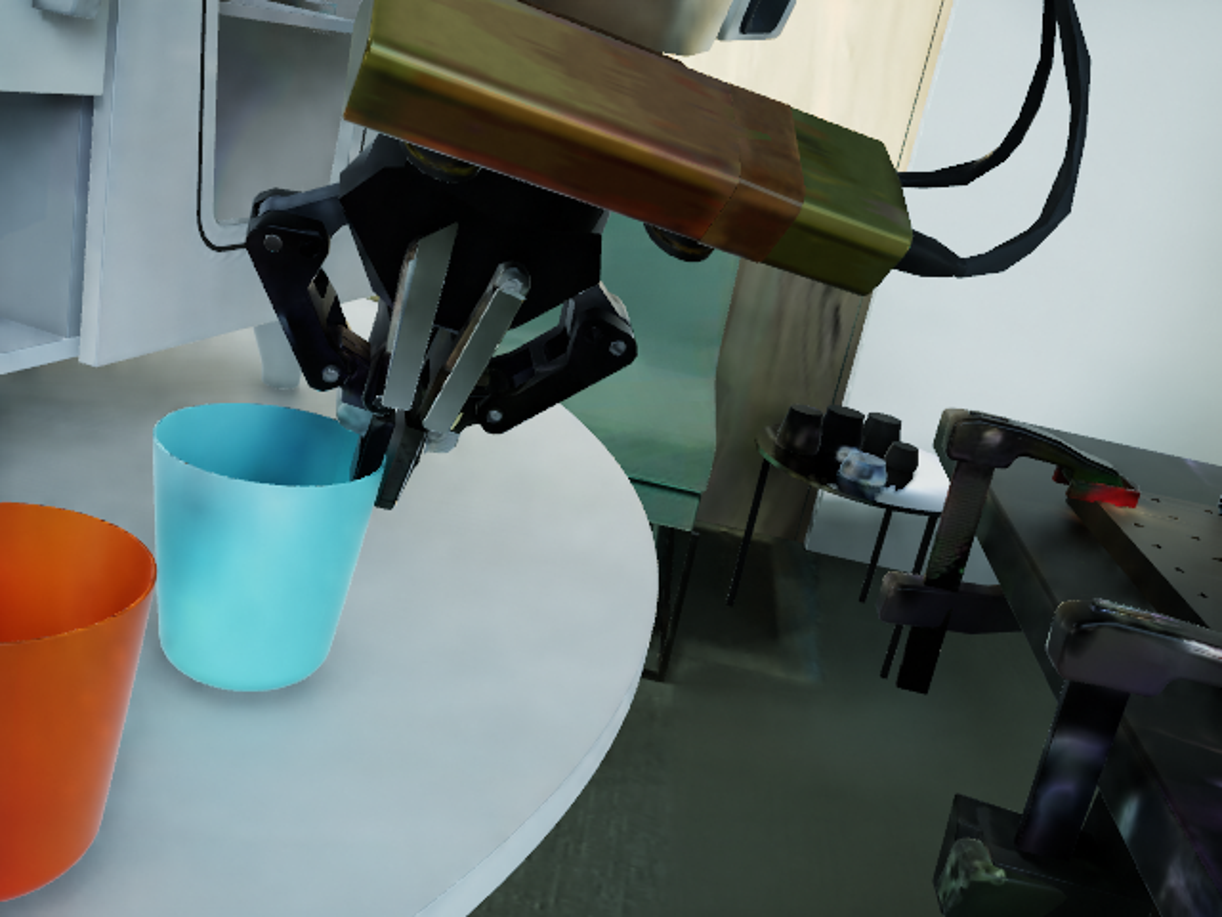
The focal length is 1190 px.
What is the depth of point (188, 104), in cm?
50.4
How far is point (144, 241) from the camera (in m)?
0.504
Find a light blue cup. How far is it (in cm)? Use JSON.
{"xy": [298, 535], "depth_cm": 38.1}
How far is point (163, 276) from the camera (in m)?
0.522
